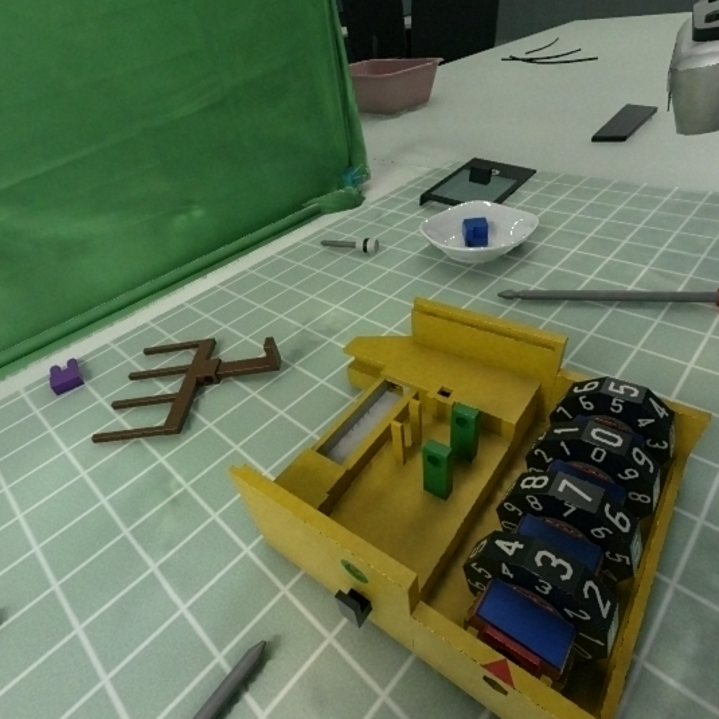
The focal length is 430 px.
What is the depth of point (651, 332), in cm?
38.5
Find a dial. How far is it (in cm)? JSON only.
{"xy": [585, 452], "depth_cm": 22.8}
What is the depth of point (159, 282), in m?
0.555
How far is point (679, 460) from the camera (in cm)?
26.6
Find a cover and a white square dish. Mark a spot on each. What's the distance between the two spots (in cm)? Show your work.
Cover: at (480, 179), depth ≈ 66.7 cm
White square dish: at (442, 227), depth ≈ 55.4 cm
Gap across the image ≈ 14.2 cm
Depth gap = 66.7 − 55.4 = 11.3 cm
Straight-line distance = √(gap across the image² + depth gap²) = √(14.2² + 11.3²) = 18.1 cm
